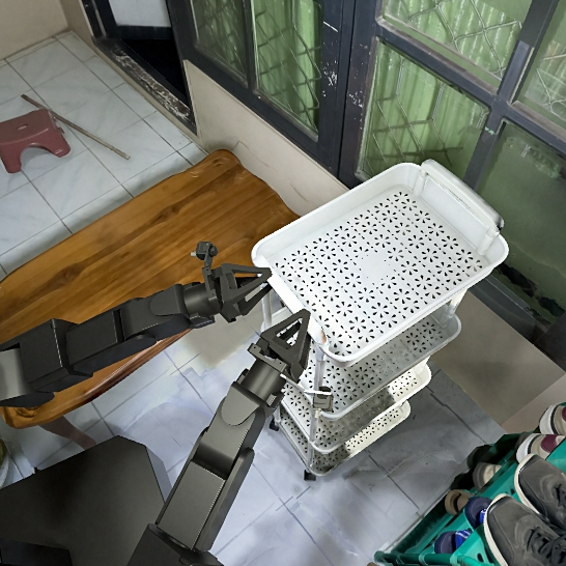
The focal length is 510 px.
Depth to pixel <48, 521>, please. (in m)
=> 1.30 m
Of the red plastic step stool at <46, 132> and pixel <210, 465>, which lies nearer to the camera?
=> pixel <210, 465>
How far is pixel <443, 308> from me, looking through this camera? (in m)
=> 1.15 m
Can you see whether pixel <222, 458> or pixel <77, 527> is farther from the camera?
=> pixel <77, 527>
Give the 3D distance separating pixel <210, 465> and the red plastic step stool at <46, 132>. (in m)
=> 2.03 m
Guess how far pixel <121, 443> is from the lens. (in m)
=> 1.41 m
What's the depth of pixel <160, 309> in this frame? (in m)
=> 0.80 m
